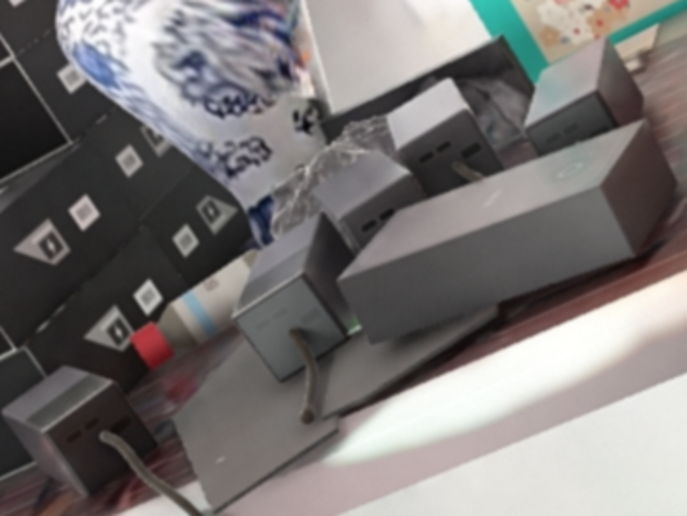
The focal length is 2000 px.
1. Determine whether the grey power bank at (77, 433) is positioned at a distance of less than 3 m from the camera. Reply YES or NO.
YES.
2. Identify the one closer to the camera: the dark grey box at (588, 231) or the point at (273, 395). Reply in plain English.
The dark grey box at (588, 231) is closer to the camera.
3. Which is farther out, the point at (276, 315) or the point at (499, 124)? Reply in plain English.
That's the point at (499, 124).
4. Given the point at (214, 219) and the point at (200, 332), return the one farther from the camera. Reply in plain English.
The point at (214, 219) is farther.
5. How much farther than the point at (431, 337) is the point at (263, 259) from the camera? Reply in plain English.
The point at (263, 259) is 0.178 m farther back.
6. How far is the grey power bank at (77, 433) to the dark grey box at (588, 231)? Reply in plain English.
I get 0.354 m.
